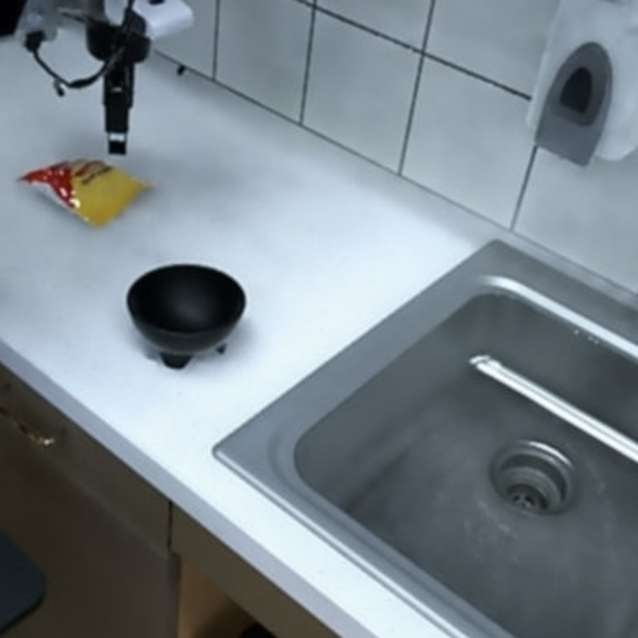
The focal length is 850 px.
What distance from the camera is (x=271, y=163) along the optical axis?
50.55 inches

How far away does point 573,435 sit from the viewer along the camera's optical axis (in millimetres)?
1083

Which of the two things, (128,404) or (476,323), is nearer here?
(128,404)

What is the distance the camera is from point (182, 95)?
1423 millimetres

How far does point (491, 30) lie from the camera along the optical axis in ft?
3.558

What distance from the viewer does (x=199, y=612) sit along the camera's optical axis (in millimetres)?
1109

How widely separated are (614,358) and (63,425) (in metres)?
0.652

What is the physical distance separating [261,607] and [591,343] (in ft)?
1.629

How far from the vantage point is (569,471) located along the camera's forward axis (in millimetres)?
1046

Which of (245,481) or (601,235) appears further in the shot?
(601,235)

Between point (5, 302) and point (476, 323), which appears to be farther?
point (476, 323)

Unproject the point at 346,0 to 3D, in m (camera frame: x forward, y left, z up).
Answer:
(1.215, -0.041, 0.467)

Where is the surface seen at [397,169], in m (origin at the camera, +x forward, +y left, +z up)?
(1.294, -0.122, 0.231)

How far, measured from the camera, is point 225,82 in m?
1.459

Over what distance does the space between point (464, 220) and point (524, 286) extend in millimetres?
167

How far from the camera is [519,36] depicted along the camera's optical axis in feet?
3.488

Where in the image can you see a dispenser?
(576,120)

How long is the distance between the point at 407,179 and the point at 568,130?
0.368m

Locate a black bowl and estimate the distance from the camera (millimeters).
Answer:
(171,302), 967 millimeters
